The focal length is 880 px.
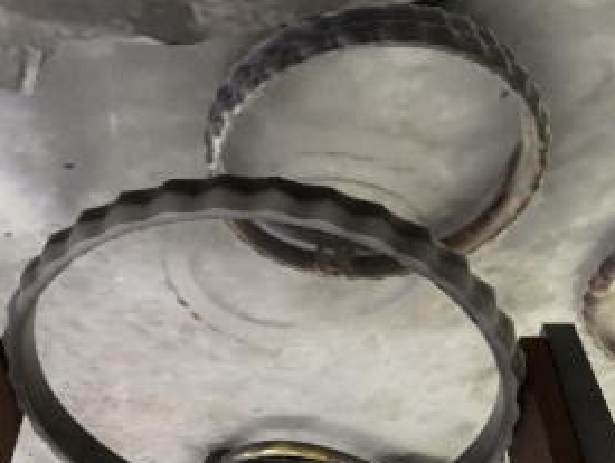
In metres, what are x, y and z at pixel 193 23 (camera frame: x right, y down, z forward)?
(-0.016, -0.029, 0.124)

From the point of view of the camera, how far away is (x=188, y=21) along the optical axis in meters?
0.12

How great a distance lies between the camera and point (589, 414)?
9.5 cm

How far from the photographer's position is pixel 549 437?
3.67 inches

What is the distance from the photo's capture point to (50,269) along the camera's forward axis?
9.2 cm

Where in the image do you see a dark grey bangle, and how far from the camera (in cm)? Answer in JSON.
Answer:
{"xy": [153, 204], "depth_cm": 8.7}

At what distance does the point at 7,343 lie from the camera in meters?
0.10

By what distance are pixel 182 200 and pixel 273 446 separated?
16.9 centimetres

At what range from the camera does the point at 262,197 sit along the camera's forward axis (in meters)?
0.09

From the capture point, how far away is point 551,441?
0.09m

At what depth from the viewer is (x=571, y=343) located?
0.10 metres

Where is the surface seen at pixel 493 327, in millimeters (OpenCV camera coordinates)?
(19, 10, 92)
